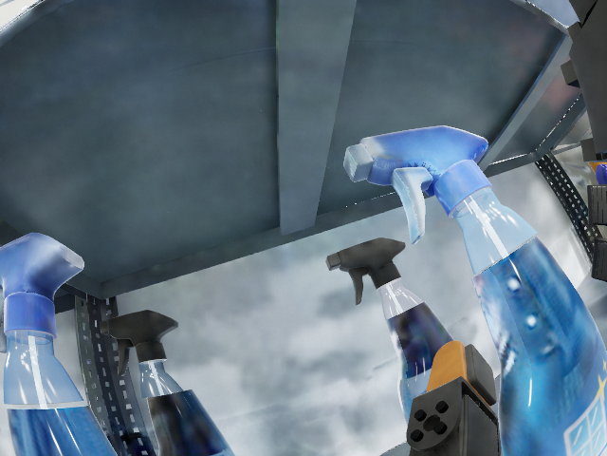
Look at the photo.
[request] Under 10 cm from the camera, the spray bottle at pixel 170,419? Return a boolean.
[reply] False
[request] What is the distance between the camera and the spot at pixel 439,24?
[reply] Approx. 18.3 cm
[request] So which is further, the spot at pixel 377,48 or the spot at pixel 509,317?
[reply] The spot at pixel 377,48
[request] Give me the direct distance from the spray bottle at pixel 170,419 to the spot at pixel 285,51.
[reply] Approx. 31.3 cm
